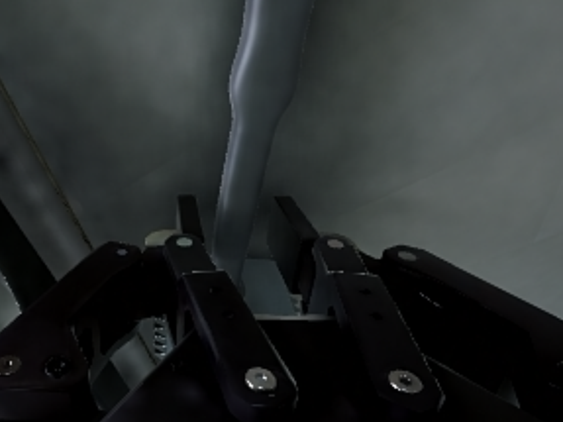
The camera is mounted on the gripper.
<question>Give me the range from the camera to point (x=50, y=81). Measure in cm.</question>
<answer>12cm</answer>
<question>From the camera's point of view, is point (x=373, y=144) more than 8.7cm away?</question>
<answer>Yep</answer>
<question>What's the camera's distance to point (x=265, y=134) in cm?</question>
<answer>14cm</answer>
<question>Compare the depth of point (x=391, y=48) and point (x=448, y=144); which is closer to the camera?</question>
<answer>Point (x=391, y=48)</answer>
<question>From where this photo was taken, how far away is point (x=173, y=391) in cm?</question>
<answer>7cm</answer>
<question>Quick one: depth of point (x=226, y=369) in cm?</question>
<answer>7cm</answer>
